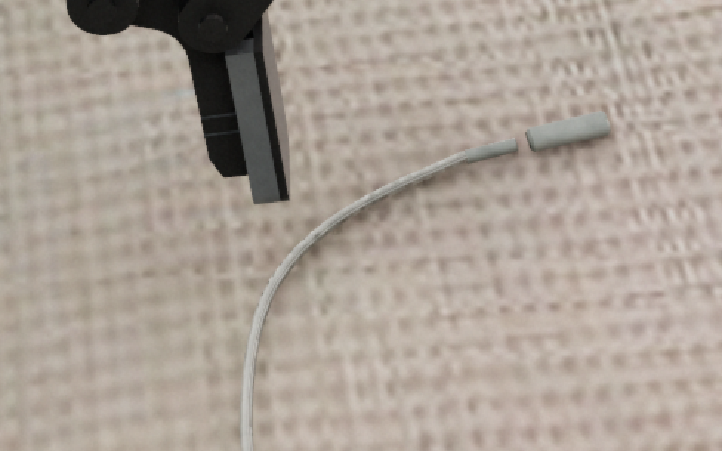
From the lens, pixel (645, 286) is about 65 cm away.
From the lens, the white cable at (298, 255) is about 67 cm away.
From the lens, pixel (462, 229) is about 67 cm away.
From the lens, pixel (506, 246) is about 67 cm away.
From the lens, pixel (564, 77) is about 71 cm away.
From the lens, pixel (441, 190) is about 69 cm away.
